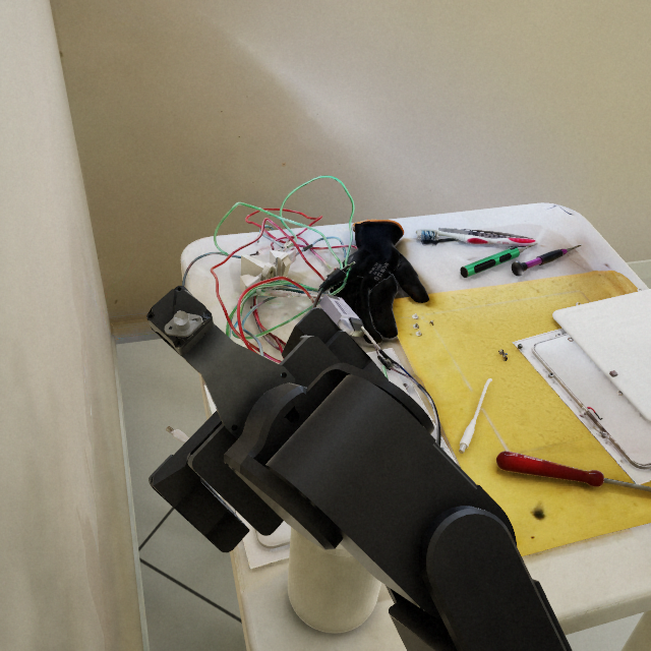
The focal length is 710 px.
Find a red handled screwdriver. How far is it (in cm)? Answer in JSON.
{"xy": [556, 469], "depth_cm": 69.8}
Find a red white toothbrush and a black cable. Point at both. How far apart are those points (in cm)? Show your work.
Red white toothbrush: pixel (462, 237), depth ≈ 99.5 cm
Black cable: pixel (388, 358), depth ≈ 80.2 cm
Gap across the image ≈ 20.2 cm
Depth gap = 99.5 - 80.2 = 19.3 cm
Total distance = √(gap across the image² + depth gap²) = √(20.2² + 19.3²) = 27.9 cm
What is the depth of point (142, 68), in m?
1.379
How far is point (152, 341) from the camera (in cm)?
183.3
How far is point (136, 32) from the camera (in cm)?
133.2
